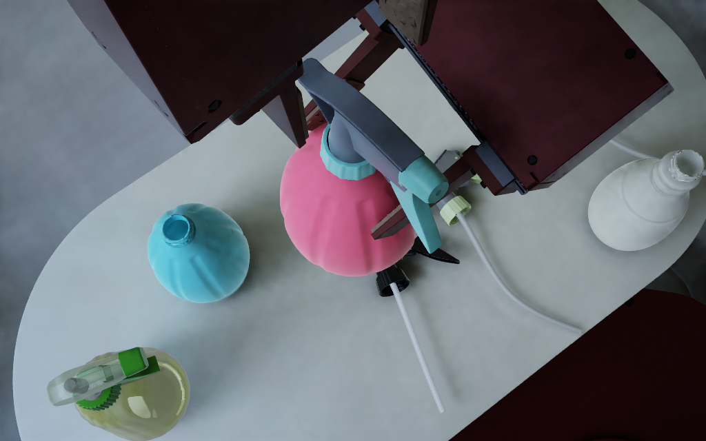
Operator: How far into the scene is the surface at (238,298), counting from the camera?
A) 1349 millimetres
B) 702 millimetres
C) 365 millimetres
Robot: B)
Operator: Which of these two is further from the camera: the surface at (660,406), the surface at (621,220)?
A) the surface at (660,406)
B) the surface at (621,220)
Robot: A)
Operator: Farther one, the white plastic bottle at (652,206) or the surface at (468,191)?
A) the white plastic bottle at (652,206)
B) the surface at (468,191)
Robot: B)
